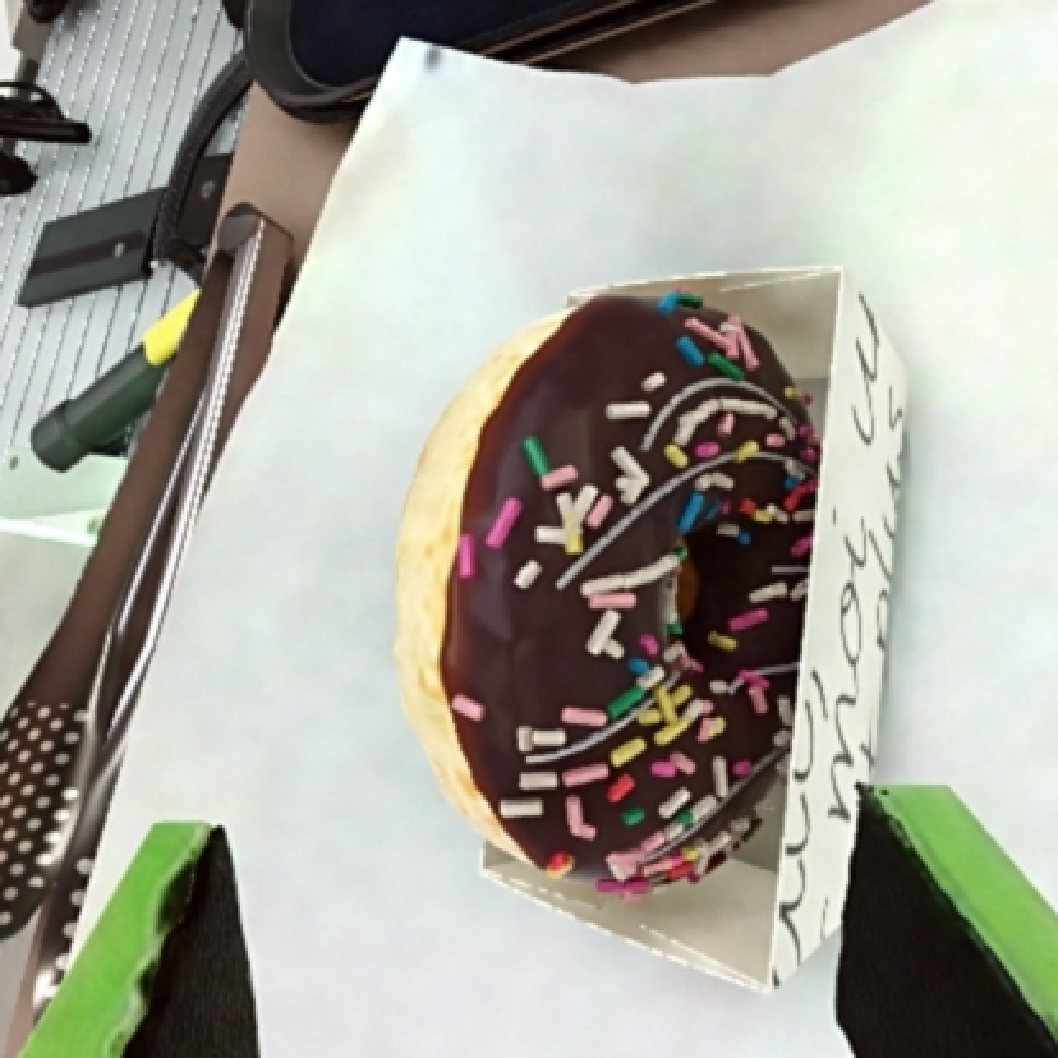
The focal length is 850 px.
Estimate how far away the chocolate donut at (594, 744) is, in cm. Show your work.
True size ≈ 8.5 cm
Edges: (570, 881), (631, 293)
Apparent size = √((631 − 570)² + (881 − 293)²) = 591 px
Distance = focal length × true size / apparent size = 850 × 8.5 / 591 = 12.2 cm
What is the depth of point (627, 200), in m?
0.194
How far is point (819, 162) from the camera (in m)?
0.173
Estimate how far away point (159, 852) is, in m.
0.065
